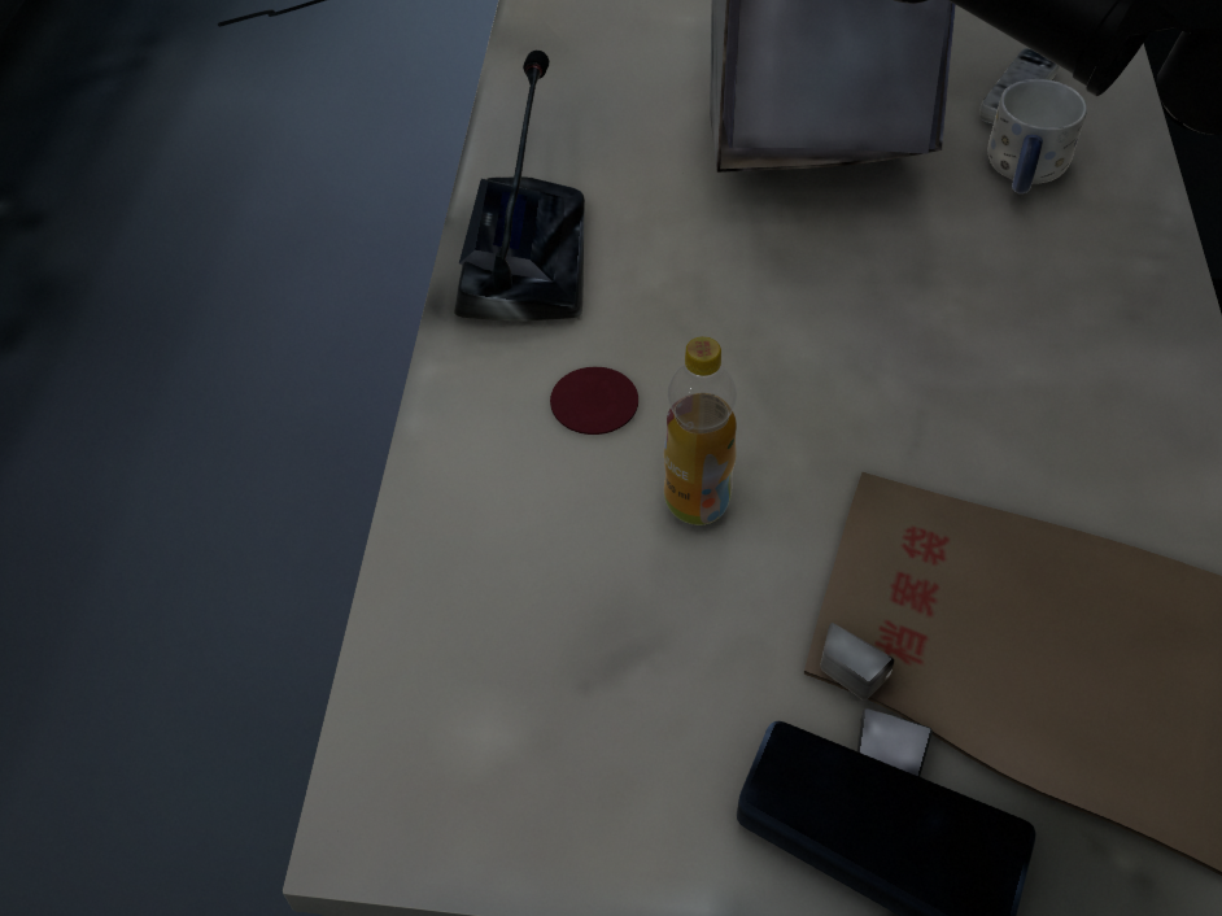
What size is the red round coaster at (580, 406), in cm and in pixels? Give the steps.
True size ≈ 9.0 cm
Opposite edges: (550, 400), (638, 400)
Size in pixels = 638 - 550 = 88 px
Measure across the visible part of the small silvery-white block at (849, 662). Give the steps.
True size ≈ 5.8 cm
Opposite edges: (823, 647), (884, 682)
Size in pixels = √((884 - 823)² + (682 - 647)²) = 70 px
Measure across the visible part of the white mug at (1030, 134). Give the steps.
True size ≈ 9.5 cm
Opposite edges: (993, 124), (1075, 148)
Size in pixels = √((1075 - 993)² + (148 - 124)²) = 85 px
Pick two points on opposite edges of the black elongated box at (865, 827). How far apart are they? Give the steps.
True size ≈ 21.5 cm
Opposite edges: (746, 779), (1021, 891)
Size in pixels = √((1021 - 746)² + (891 - 779)²) = 297 px
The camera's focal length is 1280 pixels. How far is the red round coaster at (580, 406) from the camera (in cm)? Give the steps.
Depth = focal length × true size / size in pixels = 1280 × 9.0 / 88 = 130.9 cm
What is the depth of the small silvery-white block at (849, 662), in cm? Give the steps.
Depth = focal length × true size / size in pixels = 1280 × 5.8 / 70 = 106.1 cm
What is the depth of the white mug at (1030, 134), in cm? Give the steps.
Depth = focal length × true size / size in pixels = 1280 × 9.5 / 85 = 143.1 cm
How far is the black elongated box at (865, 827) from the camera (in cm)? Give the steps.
Depth = focal length × true size / size in pixels = 1280 × 21.5 / 297 = 92.7 cm
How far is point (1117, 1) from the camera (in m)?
0.93
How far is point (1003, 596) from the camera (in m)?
1.14
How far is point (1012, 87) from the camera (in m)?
1.48
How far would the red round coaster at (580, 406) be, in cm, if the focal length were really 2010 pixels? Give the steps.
Depth = focal length × true size / size in pixels = 2010 × 9.0 / 88 = 205.6 cm
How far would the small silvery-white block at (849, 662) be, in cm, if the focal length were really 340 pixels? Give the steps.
Depth = focal length × true size / size in pixels = 340 × 5.8 / 70 = 28.2 cm
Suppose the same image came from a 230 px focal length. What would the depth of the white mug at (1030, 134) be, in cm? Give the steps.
Depth = focal length × true size / size in pixels = 230 × 9.5 / 85 = 25.7 cm
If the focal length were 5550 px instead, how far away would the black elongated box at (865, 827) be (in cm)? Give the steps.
Depth = focal length × true size / size in pixels = 5550 × 21.5 / 297 = 401.8 cm
